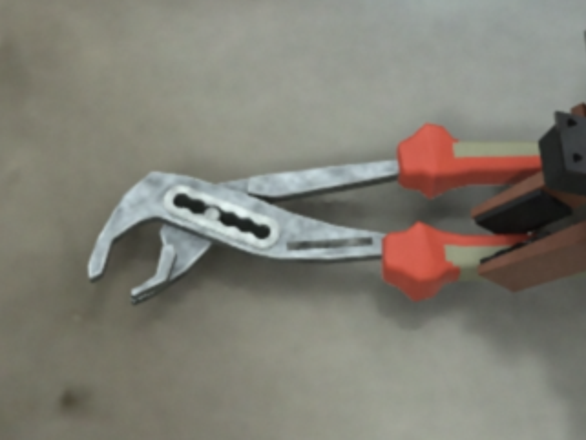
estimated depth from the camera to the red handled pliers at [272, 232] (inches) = 22.2
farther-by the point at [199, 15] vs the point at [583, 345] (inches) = 4.2
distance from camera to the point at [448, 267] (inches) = 21.8
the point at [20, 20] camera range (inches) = 26.5
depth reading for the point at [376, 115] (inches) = 25.1
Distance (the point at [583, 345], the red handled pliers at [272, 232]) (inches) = 5.9
